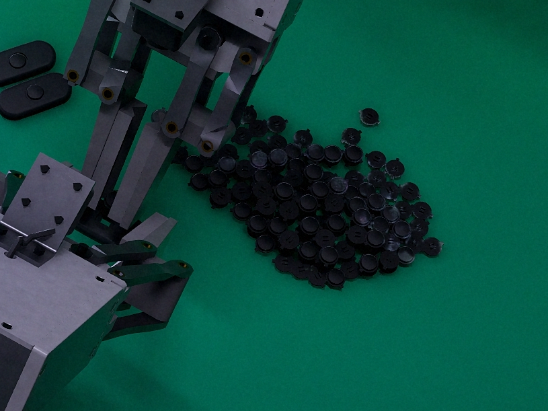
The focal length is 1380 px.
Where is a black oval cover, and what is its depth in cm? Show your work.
Pixel: (0, 71)
Endpoints: (13, 47), (23, 80)
Size in the image = sqrt((23 - 13)**2 + (80 - 47)**2) = 34 px
Real size ~ 2.1 cm
Depth = focal length * real size / size in the image = 1380 * 2.1 / 34 = 85.2 cm
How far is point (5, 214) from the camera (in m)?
0.583
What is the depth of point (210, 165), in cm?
80.5
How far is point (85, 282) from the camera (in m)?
0.572
